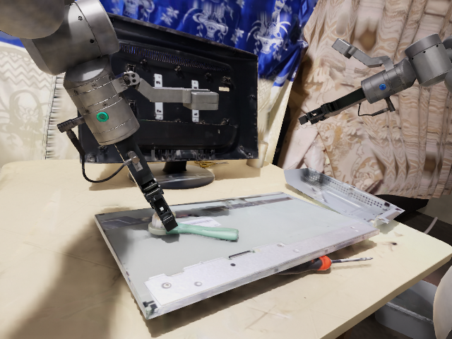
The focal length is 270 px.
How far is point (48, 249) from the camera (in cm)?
37.8
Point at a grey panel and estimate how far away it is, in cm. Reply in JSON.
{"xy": [179, 259], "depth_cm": 35.4}
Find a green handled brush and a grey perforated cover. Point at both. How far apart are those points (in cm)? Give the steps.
Green handled brush: at (155, 224), depth: about 42.0 cm
Grey perforated cover: at (354, 209), depth: about 69.7 cm
Gap across the image: about 44.2 cm
Depth gap = 69.7 - 42.0 = 27.7 cm
Straight-line distance = sqrt(gap across the image^2 + depth gap^2) = sqrt(44.2^2 + 27.7^2) = 52.2 cm
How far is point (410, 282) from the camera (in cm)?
45.7
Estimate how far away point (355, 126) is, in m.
1.294
